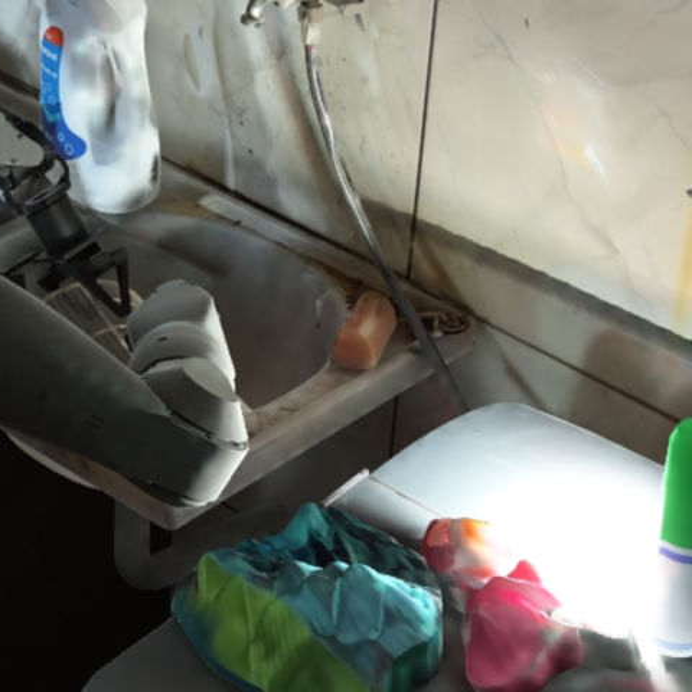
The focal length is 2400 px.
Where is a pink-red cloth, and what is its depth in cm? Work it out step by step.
Location: (506, 624)
Edge pixels: (465, 665), (565, 603)
Span in pixels = sqrt((565 - 465)^2 + (665 - 603)^2) = 118 px
True span: about 11.3 cm
Distance from the camera = focal length * true span / span in pixels = 2400 * 11.3 / 118 = 229.8 cm
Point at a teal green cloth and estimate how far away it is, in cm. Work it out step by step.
Location: (293, 594)
Edge pixels: (173, 597), (441, 597)
Span in pixels = 441 - 173 = 268 px
True span: about 25.0 cm
Distance from the camera = focal length * true span / span in pixels = 2400 * 25.0 / 268 = 223.9 cm
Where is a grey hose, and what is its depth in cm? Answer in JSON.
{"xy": [320, 111], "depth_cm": 271.2}
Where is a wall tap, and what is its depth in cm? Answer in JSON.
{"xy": [306, 18], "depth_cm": 266.8}
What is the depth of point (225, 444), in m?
2.070
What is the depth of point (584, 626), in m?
2.184
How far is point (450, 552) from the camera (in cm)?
226.2
